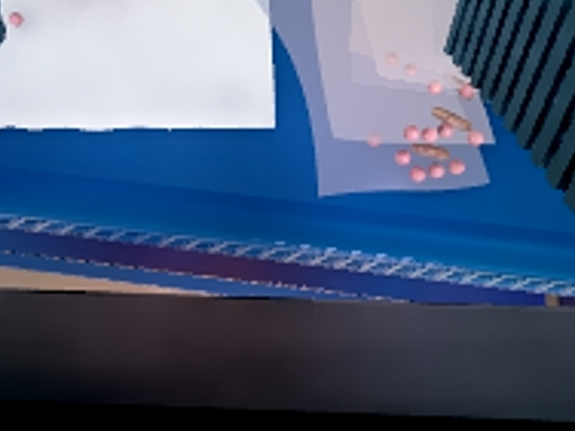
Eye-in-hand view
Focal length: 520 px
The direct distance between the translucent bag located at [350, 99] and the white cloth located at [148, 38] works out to 9.6 centimeters.
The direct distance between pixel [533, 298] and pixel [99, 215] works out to 74.8 centimeters.
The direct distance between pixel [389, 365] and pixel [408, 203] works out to 21.0 centimeters.
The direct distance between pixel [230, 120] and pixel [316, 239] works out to 6.2 centimeters.
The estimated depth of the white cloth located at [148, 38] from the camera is 22.2 centimeters.
